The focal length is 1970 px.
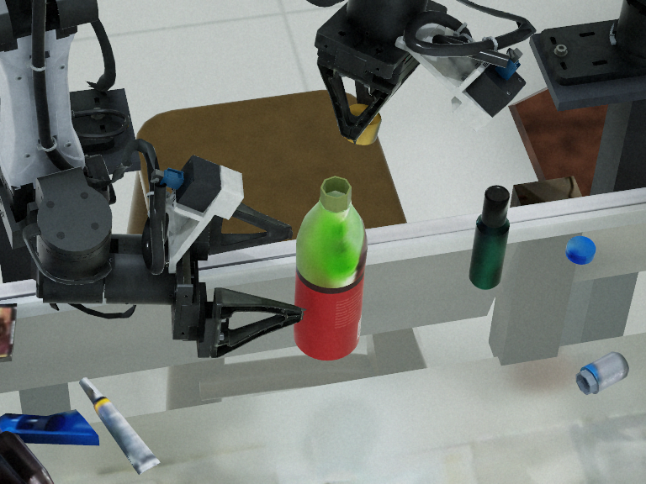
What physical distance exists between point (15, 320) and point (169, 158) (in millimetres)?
625

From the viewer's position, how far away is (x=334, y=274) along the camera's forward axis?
1561mm

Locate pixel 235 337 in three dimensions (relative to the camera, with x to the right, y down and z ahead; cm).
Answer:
(-7.0, 7.6, 157.7)

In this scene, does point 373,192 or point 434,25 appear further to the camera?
point 373,192

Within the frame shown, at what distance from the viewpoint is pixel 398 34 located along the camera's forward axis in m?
1.43

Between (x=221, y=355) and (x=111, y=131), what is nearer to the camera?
(x=221, y=355)

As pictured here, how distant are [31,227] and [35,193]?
52 mm

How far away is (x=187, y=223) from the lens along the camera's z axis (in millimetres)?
1554

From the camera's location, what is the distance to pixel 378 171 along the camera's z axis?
7.348ft

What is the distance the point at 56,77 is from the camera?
1.47 meters

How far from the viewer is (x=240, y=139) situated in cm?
226.7

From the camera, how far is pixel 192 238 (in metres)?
1.54

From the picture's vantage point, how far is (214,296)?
1542 millimetres

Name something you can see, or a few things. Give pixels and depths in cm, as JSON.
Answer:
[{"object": "dark green bottle", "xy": [484, 276], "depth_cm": 168.7}, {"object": "small bottle", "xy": [595, 381], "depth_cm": 161.9}, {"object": "silver-grey glue tube", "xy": [127, 439], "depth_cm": 156.8}]

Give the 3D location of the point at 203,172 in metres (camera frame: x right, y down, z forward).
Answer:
(-0.092, -0.054, 1.521)

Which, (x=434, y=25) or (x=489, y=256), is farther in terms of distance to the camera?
(x=489, y=256)

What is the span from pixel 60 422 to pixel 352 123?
0.34m

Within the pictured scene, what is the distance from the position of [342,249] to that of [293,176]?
2.270 feet
